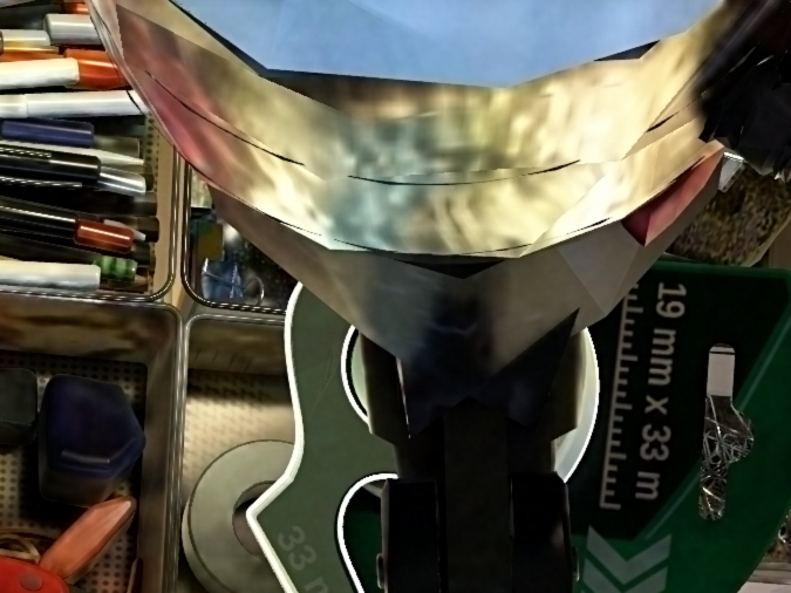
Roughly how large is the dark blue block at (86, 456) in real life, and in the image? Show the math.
Real size ≈ 4.3 cm
Opposite edges: (77, 506), (102, 380)
Size in the image = sqrt((102 - 77)^2 + (506 - 380)^2) = 128 px
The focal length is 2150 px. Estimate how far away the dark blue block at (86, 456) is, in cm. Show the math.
Distance from the camera = focal length * real size / size in the image = 2150 * 4.3 / 128 = 72.2 cm
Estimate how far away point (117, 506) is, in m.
0.70
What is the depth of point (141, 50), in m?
0.22
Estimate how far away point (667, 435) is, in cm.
42.2
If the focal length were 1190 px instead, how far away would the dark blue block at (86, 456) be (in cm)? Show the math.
Distance from the camera = focal length * real size / size in the image = 1190 * 4.3 / 128 = 40.0 cm
